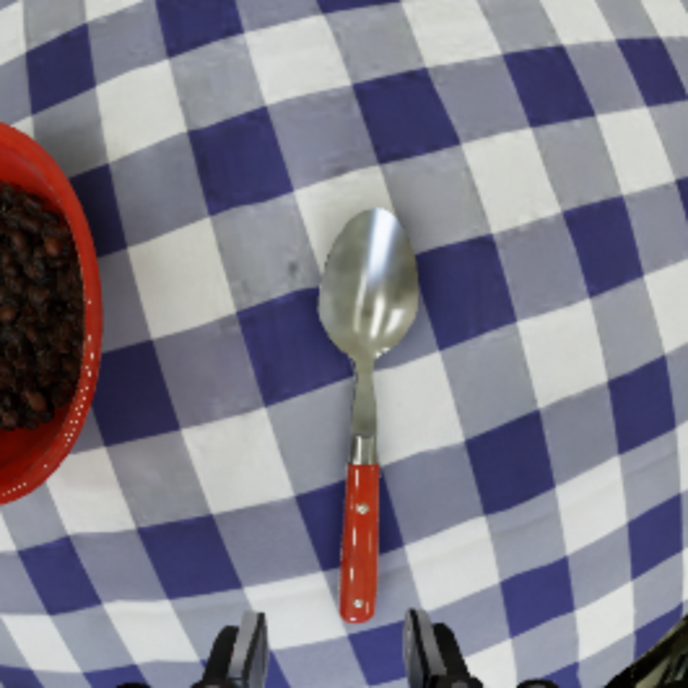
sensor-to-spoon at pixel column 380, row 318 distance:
21.0 cm
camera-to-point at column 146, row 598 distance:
21.7 cm
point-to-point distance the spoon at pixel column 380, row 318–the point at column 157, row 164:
12.4 cm
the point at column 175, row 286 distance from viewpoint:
20.6 cm
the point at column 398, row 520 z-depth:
22.0 cm
